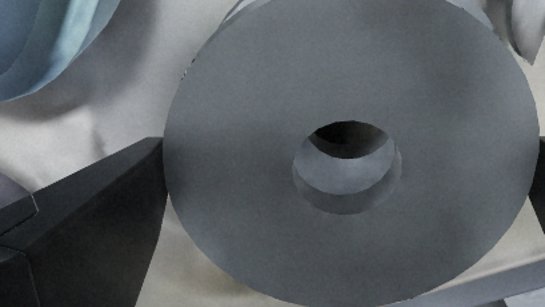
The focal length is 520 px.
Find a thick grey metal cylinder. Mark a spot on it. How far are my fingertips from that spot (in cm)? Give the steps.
Where the fingertips would meet: at (335, 161), depth ~ 11.0 cm
Thick grey metal cylinder: at (263, 52), depth ~ 9.5 cm
Ahead = object depth - fingertip depth = 9.5 - 11.0 = -1.5 cm
Right of the fingertips ~ -1.5 cm
Down from the fingertips ~ -2.1 cm
Distance = sqrt(ahead**2 + right**2 + down**2) = sqrt((-1.5)**2 + (-1.5)**2 + (-2.1)**2) = 3.0 cm
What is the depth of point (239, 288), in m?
0.158
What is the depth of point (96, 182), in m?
0.082
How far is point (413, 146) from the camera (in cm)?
10.2
